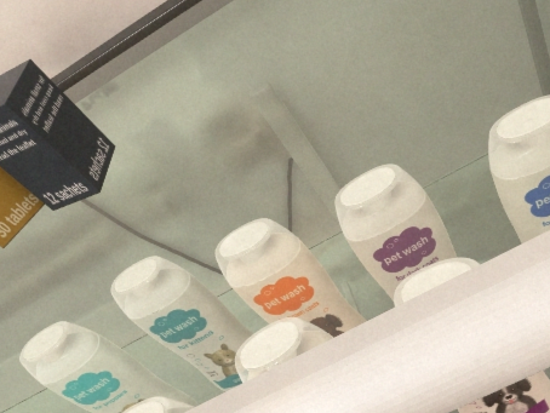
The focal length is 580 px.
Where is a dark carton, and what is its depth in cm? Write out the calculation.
Pixel: (52, 131)
Opposite edges: (11, 175), (72, 101)
Size in the image = √((72 - 11)² + (175 - 101)²) = 96 px
Actual size ≈ 8.2 cm
Distance from the camera = focal length × actual size / size in the image = 580 × 8.2 / 96 = 49.5 cm
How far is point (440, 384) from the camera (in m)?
0.250
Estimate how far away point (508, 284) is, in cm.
25.3
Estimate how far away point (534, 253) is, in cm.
25.6
